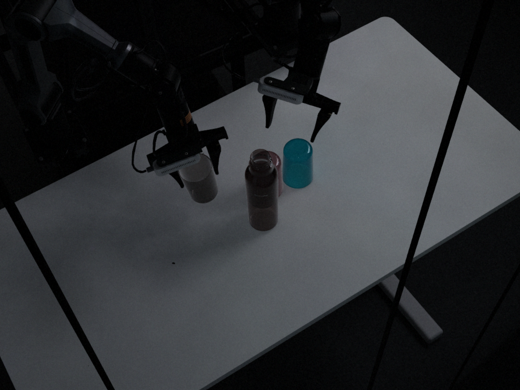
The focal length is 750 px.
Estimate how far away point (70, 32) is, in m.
1.319
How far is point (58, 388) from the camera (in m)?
1.427
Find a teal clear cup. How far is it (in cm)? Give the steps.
Location: (302, 151)
Endpoints: (282, 163), (313, 163)
Apparent size = 313 − 282 = 31 px
True size ≈ 6.6 cm
Distance from the camera = focal length × true size / apparent size = 750 × 6.6 / 31 = 159.7 cm
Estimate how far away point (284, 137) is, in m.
1.736
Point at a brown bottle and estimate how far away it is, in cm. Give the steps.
Location: (258, 209)
Endpoints: (245, 190), (277, 189)
Apparent size = √((277 − 245)² + (190 − 189)²) = 32 px
True size ≈ 6.4 cm
Distance from the camera = focal length × true size / apparent size = 750 × 6.4 / 32 = 150.0 cm
